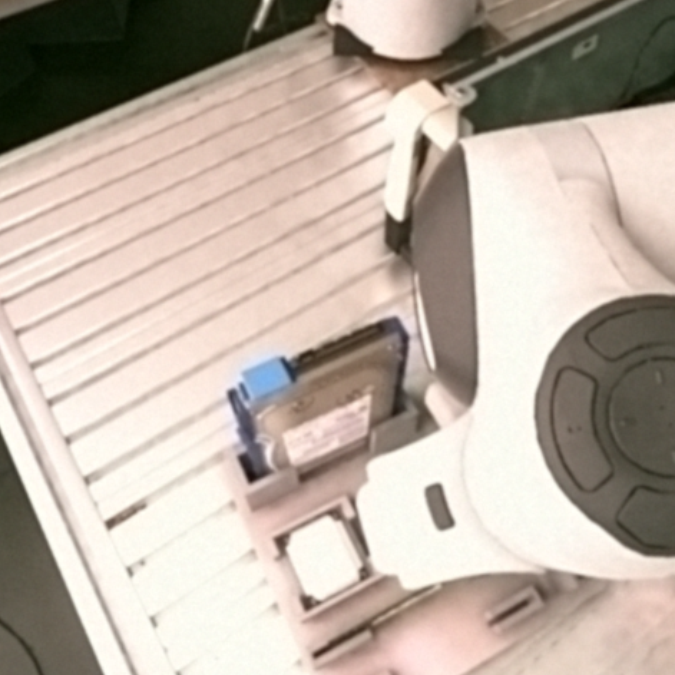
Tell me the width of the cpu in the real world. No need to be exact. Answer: roughly 4 centimetres
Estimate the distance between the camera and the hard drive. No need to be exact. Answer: roughly 41 centimetres
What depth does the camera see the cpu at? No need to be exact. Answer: roughly 47 centimetres
